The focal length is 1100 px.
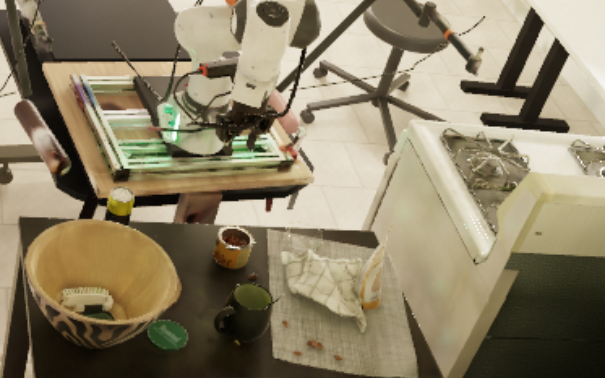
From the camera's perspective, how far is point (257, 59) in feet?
7.115

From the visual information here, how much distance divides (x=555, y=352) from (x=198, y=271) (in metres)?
0.903

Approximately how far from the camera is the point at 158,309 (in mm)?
2157

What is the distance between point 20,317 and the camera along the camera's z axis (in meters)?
2.595

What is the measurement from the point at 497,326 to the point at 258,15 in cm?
98.0

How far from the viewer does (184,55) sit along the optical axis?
3351mm

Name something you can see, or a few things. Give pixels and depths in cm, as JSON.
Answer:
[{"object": "zebra-striped bowl", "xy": [91, 255], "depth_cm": 232.8}, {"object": "cup", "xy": [242, 300], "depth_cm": 240.0}, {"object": "gray woven placemat", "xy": [388, 346], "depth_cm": 248.2}, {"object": "orange food pouch", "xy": [372, 278], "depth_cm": 251.8}, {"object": "checked white cloth", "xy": [308, 278], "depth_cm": 252.9}]

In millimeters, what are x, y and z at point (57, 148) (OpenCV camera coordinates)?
(-621, -103, 2741)

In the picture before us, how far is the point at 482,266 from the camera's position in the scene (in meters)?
2.555

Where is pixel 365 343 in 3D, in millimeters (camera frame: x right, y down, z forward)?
(141, 346, 2475)

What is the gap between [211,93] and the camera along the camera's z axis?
2709 mm

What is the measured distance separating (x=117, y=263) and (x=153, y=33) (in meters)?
1.252

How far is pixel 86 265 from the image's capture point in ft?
7.637

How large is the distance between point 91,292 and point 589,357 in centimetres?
126.0

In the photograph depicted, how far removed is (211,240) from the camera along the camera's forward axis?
8.566ft
